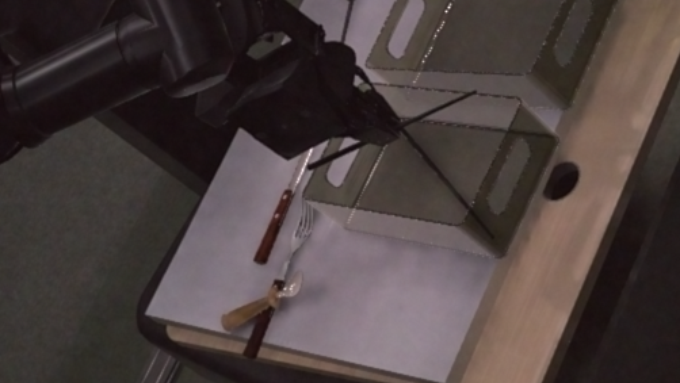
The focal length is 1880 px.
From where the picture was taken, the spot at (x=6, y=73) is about 1.84 m away.
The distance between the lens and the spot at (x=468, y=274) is 1.97 m.
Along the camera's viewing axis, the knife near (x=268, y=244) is 2.20 m out.
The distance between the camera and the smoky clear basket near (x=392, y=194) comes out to 2.11 m.
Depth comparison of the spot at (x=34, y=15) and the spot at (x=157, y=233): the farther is the spot at (x=157, y=233).
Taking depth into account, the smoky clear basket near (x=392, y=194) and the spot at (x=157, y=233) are 1.49 m apart.
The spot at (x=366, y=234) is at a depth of 2.11 m.
